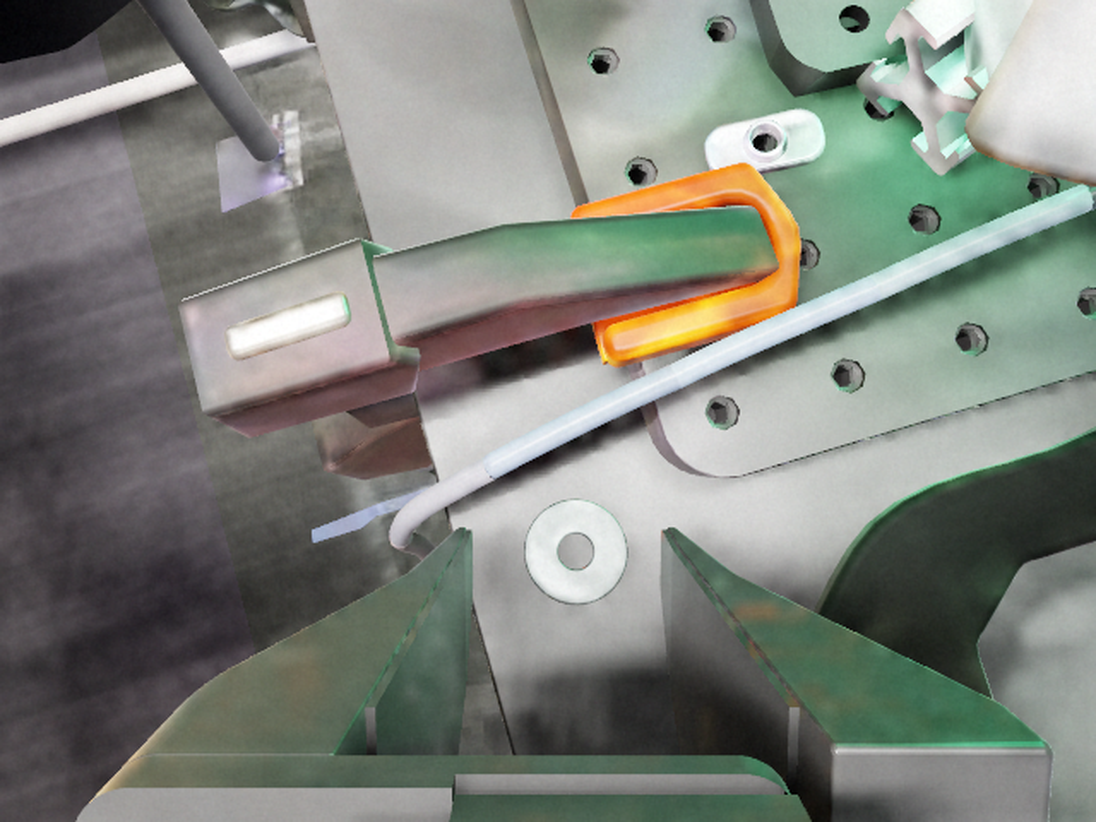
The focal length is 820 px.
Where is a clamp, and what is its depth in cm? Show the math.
Pixel: (631, 268)
Edges: (198, 396), (799, 277)
Span in pixels = √((799 - 198)² + (396 - 277)²) = 613 px
Real span ≈ 10.5 cm
Distance = focal length × real span / span in pixels = 820 × 10.5 / 613 = 14.0 cm
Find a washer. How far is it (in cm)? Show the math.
Pixel: (608, 538)
Edges: (576, 498), (576, 604)
Span in pixels = 604 - 498 = 106 px
Real span ≈ 2.0 cm
Distance = focal length × real span / span in pixels = 820 × 2.0 / 106 = 15.5 cm
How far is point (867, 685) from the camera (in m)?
0.086
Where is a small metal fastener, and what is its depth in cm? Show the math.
Pixel: (807, 136)
Edges: (705, 157), (823, 132)
Span in pixels = √((823 - 705)² + (157 - 132)²) = 121 px
Real span ≈ 2.4 cm
Distance = focal length × real span / span in pixels = 820 × 2.4 / 121 = 16.3 cm
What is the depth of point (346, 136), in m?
0.179
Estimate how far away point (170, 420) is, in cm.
102.4
